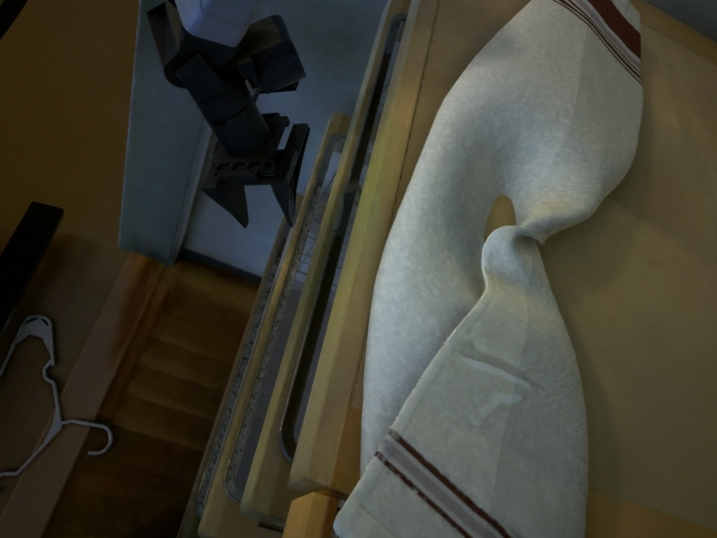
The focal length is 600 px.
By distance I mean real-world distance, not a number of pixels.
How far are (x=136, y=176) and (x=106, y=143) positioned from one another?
433 mm

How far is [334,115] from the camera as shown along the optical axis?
90.1 cm

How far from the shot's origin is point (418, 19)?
502mm

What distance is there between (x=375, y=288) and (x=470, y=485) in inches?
4.96

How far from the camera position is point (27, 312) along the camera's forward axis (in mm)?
1267

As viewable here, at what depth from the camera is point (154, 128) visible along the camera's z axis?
1025 millimetres

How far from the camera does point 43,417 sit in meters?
1.19

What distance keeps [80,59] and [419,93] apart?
56.20 inches

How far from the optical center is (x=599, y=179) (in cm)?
45.0

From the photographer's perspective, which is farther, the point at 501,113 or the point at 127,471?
the point at 127,471

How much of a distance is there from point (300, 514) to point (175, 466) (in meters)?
1.03

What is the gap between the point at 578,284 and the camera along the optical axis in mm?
440

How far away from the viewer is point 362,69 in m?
0.89

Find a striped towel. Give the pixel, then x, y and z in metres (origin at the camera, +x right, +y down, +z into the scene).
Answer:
(497, 340), at (0.078, 0.040, 0.338)

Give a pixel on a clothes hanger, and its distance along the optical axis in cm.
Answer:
[35,325], 125.5 cm

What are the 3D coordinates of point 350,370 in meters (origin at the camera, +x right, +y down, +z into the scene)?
(-0.005, 0.057, 0.340)

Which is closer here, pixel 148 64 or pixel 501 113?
pixel 501 113

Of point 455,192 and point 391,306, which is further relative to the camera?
point 455,192

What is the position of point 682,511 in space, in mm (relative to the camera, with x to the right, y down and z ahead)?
(208, 155, 387)
